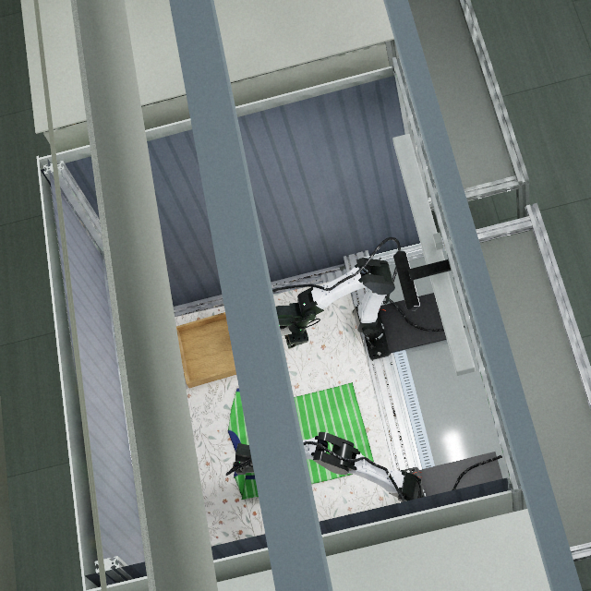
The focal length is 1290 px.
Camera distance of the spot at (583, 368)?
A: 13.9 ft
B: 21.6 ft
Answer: A
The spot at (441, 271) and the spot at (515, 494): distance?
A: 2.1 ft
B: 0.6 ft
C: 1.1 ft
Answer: A
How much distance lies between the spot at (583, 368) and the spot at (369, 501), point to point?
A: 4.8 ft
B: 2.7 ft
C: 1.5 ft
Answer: B
